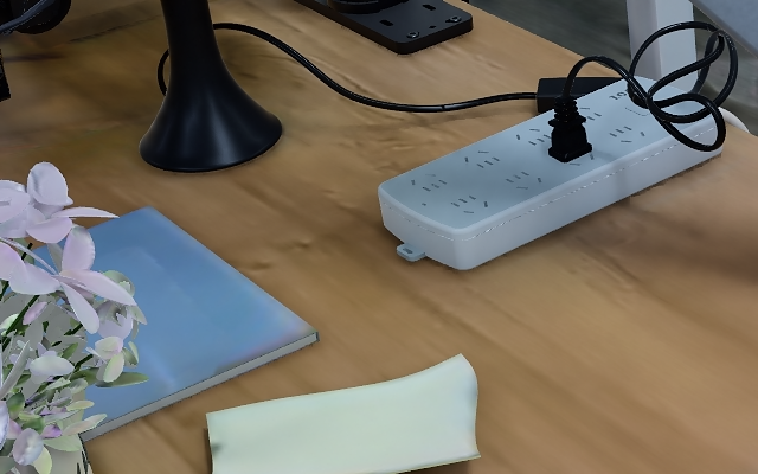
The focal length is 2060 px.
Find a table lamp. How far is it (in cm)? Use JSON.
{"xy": [194, 128], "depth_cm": 143.4}
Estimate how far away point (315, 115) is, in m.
1.492
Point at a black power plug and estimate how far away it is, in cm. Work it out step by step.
Position in the image: (567, 126)
Opposite edges: (558, 96), (572, 159)
Span in pixels = √((572 − 558)² + (159 − 96)²) = 65 px
Actual span ≈ 4.2 cm
Distance = focal length × actual span / span in pixels = 2060 × 4.2 / 65 = 133.1 cm
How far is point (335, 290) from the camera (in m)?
1.265
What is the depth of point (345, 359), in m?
1.193
